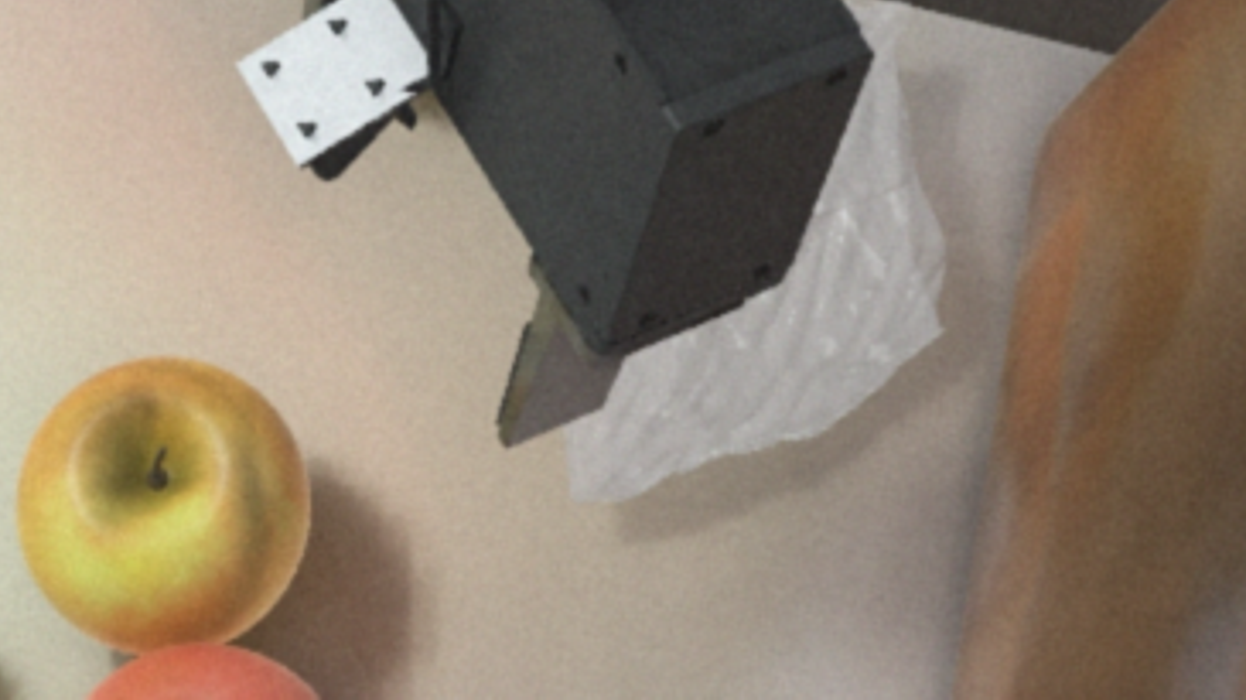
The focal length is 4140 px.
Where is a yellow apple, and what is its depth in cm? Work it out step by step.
Position in the image: (145, 510)
Edges: (17, 505), (310, 505)
Size in pixels = 310 − 17 = 293 px
Real size ≈ 7.4 cm
Depth = focal length × real size / size in pixels = 4140 × 7.4 / 293 = 104.6 cm
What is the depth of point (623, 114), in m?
0.763
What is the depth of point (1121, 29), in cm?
201.5
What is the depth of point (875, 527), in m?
1.102
